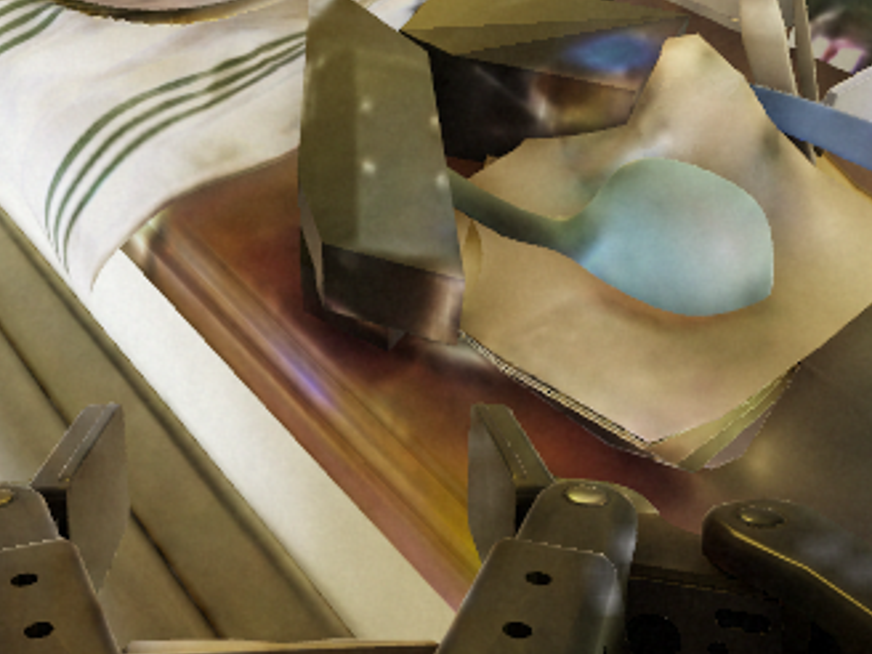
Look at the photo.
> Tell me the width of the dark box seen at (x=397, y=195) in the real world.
47 millimeters.
